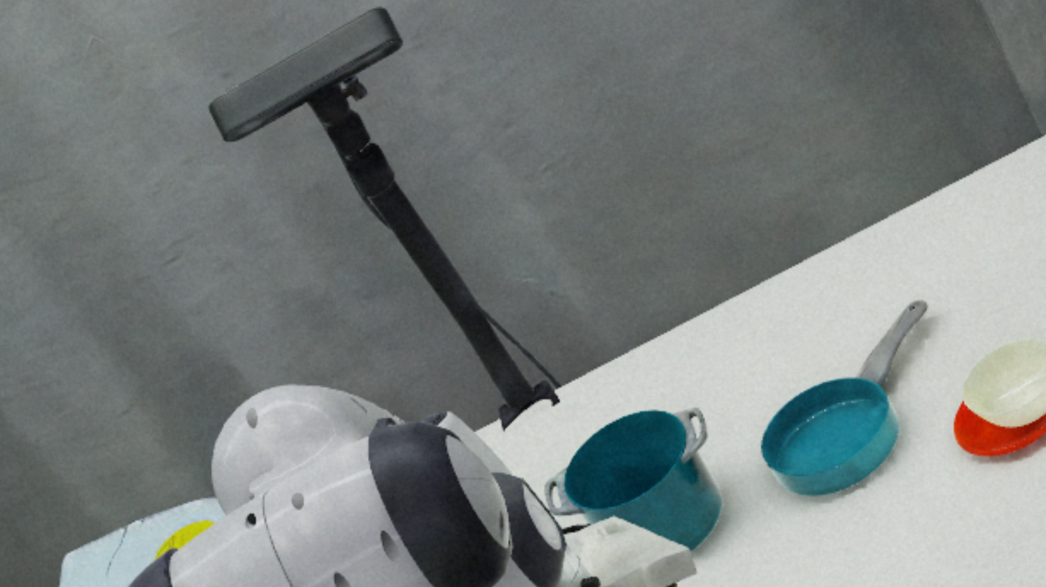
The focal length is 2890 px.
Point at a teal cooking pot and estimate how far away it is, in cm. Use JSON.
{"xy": [649, 463], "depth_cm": 245.5}
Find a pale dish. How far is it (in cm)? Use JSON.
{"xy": [1026, 377], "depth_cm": 231.1}
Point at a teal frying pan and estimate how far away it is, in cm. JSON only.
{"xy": [801, 442], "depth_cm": 241.8}
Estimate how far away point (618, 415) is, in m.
2.58
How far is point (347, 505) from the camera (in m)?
1.52
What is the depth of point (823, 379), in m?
2.47
